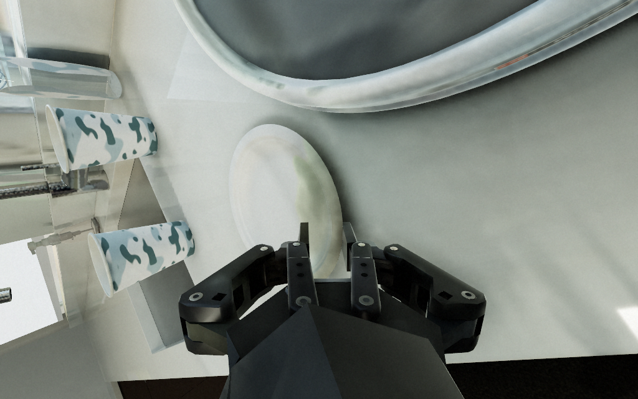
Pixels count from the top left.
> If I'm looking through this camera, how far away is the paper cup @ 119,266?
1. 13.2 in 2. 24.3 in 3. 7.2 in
1
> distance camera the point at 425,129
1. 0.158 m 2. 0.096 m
1
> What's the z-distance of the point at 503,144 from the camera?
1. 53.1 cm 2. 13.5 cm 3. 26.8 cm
2
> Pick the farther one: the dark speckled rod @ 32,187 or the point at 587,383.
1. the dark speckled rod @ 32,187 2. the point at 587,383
2
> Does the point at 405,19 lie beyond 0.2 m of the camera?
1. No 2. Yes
1
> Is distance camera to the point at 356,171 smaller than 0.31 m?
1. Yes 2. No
1
